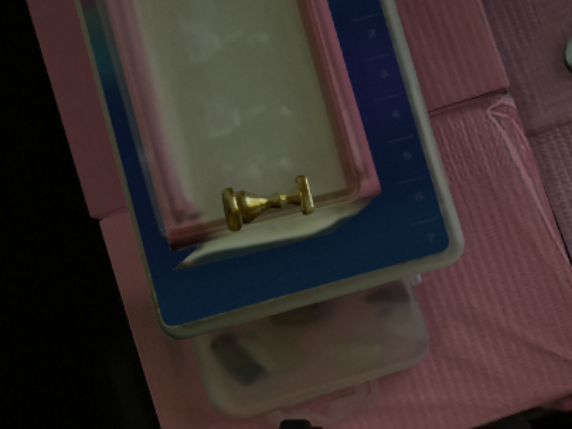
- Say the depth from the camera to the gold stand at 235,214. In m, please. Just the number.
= 0.218
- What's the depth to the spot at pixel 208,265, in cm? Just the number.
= 24.5
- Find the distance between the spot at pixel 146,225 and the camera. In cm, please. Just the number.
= 24.6
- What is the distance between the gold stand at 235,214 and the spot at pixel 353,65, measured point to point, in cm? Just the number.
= 6.8
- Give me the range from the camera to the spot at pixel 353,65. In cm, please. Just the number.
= 24.8
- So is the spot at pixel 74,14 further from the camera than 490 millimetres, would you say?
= no
